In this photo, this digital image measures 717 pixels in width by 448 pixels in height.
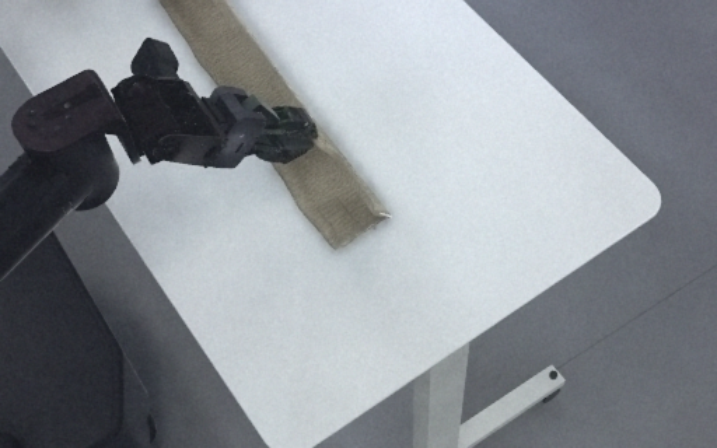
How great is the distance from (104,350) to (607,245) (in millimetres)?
900

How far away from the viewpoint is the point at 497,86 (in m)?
1.425

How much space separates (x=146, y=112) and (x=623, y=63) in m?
1.664

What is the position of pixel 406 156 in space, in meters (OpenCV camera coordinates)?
(0.065, -0.092, 1.370)

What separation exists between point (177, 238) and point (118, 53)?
1.109 feet

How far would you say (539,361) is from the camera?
6.717 ft

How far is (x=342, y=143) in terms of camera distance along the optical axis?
1385 millimetres

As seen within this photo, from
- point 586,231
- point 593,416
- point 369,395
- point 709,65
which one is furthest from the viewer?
point 709,65

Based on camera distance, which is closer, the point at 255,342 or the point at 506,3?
the point at 255,342

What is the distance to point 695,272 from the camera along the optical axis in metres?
2.145

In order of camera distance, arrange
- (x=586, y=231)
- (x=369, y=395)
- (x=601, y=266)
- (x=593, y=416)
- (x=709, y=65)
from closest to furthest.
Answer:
1. (x=369, y=395)
2. (x=586, y=231)
3. (x=593, y=416)
4. (x=601, y=266)
5. (x=709, y=65)

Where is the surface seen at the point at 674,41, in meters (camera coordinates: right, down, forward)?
(0.773, -0.447, 2.489)

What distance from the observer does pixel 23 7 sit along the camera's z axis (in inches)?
60.83

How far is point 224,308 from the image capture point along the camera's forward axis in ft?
4.139

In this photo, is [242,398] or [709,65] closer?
[242,398]

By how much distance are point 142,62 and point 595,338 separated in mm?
1233

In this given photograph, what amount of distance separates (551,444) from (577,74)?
3.067ft

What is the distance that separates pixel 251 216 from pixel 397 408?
0.800m

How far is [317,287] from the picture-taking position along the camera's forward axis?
1271 millimetres

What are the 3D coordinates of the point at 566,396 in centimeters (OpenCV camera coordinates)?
(41.0, 34.1, 200.6)

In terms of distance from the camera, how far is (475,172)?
135.1 centimetres

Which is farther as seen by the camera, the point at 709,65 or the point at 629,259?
the point at 709,65

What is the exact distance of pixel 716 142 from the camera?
91.45 inches
